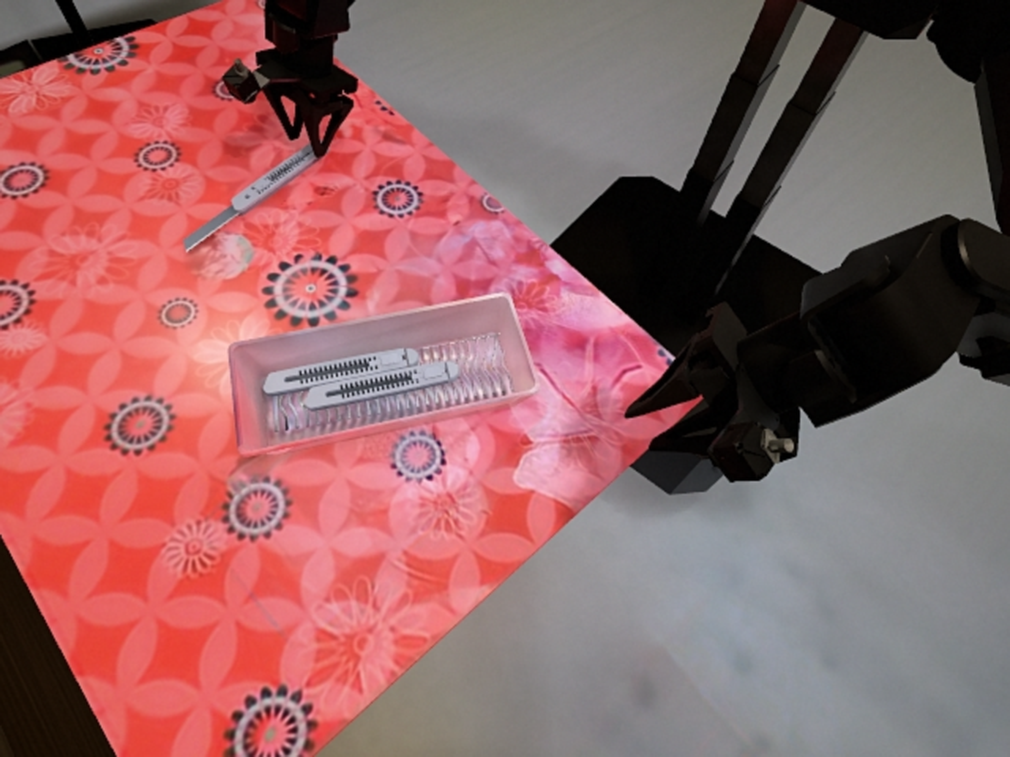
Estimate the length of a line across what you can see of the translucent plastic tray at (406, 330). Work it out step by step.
Actual size ≈ 28.3 cm
Edges: (233, 402), (528, 347)
Apparent size = √((528 − 233)² + (402 − 347)²) = 300 px
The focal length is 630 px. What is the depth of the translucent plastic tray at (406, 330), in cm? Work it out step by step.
Distance = focal length × actual size ÷ apparent size = 630 × 28.3 ÷ 300 = 59.4 cm
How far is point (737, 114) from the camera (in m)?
0.98
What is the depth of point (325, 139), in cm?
77.2
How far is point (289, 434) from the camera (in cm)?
60.8
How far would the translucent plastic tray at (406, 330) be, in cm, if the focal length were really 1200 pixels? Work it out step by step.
Distance = focal length × actual size ÷ apparent size = 1200 × 28.3 ÷ 300 = 113.2 cm
